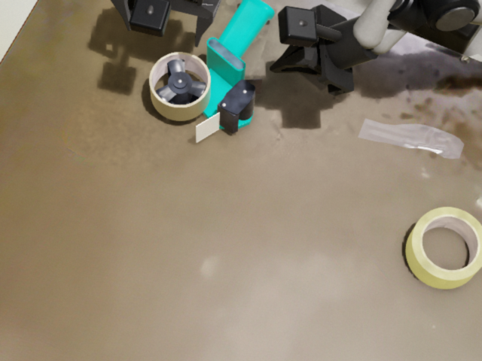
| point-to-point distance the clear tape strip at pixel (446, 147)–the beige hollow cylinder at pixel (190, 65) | 0.4 m |
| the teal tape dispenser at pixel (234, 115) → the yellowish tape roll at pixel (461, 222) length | 0.3 m |
